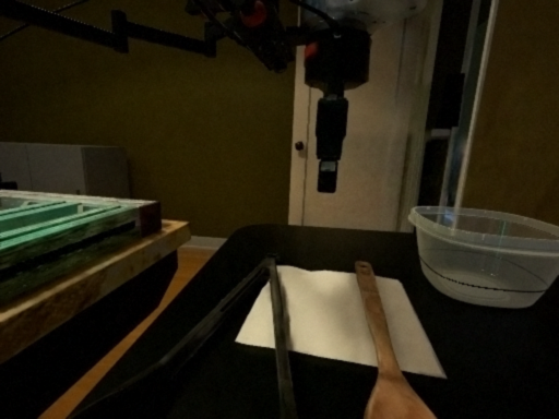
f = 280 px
Input: For the empty clear plastic bowl at (520, 259) and the wooden spoon at (397, 398), whose distance to the camera is larger?
Output: the empty clear plastic bowl
Input: From the camera's point of view, is point (486, 170) more than 60 cm away?
Output: yes
Input: Estimate the camera's range to point (245, 295).
Output: about 31.0 cm
Input: I want the one farther from the camera, point (352, 140) or point (256, 328).
Output: point (352, 140)
Input: What distance separates point (141, 33) from the camera?
Output: about 65.1 cm
Input: distance from camera to point (268, 100)?
Output: about 214.1 cm
Input: Less than 100 cm between the lens and point (356, 181)?
Output: no
Input: Report the point-to-point distance between the empty clear plastic bowl at (520, 259) and the wooden spoon at (397, 398).
Output: about 20.4 cm
